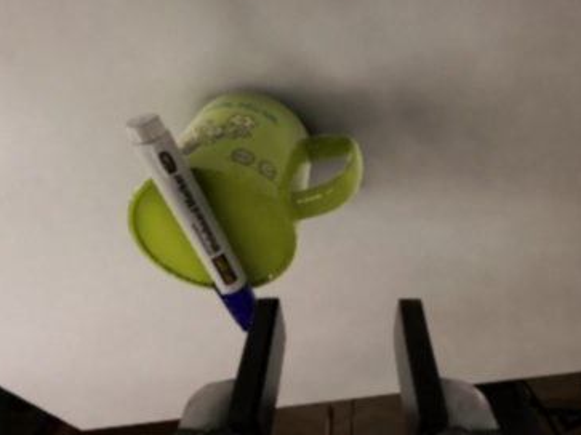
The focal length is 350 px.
- How far are the white marker located at (221, 266) and the yellow green cup located at (253, 139) from each other?
- Roughly 7 centimetres.
- Please report the distance between the lens and the yellow green cup located at (253, 139).
- Roughly 19 centimetres.
- Estimate how far from the lens the white marker located at (221, 266) is.
- Roughly 18 centimetres.
- Checking: how far is the point at (50, 98) from my camera right now?
- Roughly 26 centimetres.
